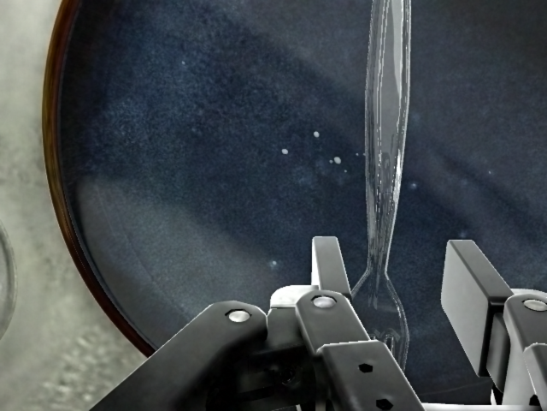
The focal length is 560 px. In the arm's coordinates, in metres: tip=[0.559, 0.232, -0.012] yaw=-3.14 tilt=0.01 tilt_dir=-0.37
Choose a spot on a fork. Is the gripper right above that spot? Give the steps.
Fork: at (385, 220)
Spot straight below the gripper: (378, 238)
Gap right in the image ≈ 0.002 m
Gap up in the image ≈ 0.007 m
Image right, in the arm's axes = (cos(yaw), sin(yaw)) = (cos(-3.14), sin(-3.14)) = (-1.000, -0.002)
Image up, in the arm's axes = (-sin(yaw), cos(yaw)) = (0.002, -1.000)
Move = gap right × image right + gap up × image up = 0.002 × (-1.000, -0.002) + 0.007 × (0.002, -1.000) = (-0.002, -0.007) m
Goal = tip + move = (0.559, 0.232) + (-0.002, -0.007) = (0.557, 0.225) m
Length of the move = √((-0.002)² + (-0.007)²) = 0.007 m
Lined up (within 0.02 m)? 0.007 < 0.02, so yes
